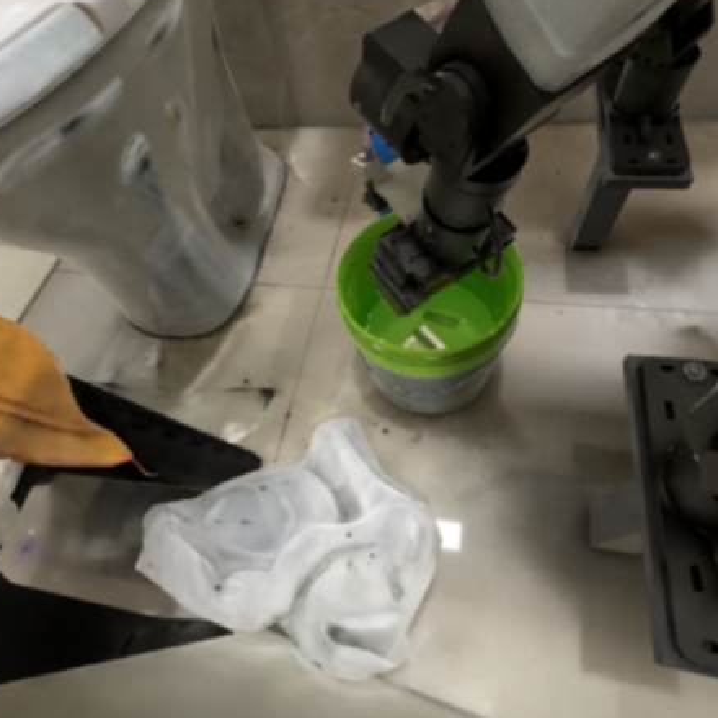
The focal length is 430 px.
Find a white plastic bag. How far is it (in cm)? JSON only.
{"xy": [341, 585], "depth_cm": 35.8}
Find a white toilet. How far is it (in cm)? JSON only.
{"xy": [66, 181], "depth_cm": 35.7}
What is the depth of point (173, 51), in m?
0.426
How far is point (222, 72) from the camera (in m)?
0.680
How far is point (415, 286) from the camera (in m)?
0.374
